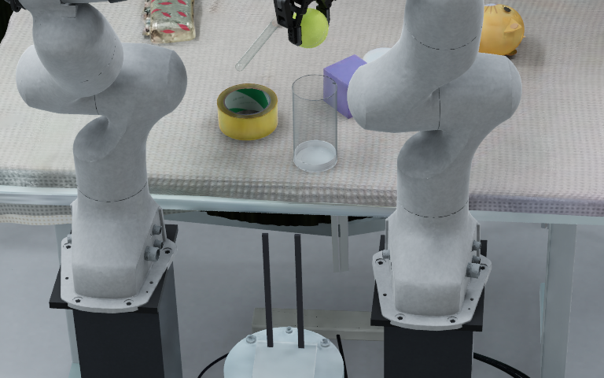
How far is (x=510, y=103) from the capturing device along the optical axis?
9.595 ft

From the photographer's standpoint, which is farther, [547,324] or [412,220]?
[547,324]

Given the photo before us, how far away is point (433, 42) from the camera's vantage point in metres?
2.753

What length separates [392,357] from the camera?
3.201m

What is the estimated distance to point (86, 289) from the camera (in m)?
3.100

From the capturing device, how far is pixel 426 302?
3.040 meters

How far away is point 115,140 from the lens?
3010mm

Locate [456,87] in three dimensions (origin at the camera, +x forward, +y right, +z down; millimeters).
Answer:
(2905, 224, -148)

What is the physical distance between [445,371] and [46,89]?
79.2 centimetres

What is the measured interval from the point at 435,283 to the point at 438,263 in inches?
1.21

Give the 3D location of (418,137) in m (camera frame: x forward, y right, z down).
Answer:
(3.028, 0.176, -0.078)

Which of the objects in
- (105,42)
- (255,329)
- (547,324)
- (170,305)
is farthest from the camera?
(255,329)

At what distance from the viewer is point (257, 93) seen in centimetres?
348.1

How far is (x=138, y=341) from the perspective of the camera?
3240 millimetres

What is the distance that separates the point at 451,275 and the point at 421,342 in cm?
18.2

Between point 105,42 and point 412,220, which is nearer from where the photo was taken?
point 105,42

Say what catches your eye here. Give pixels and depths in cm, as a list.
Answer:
- clear cylinder (311, 94): 335.6 cm
- tennis ball (311, 35): 328.1 cm
- clear tube (272, 28): 368.1 cm

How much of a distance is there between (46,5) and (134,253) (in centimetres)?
52.5
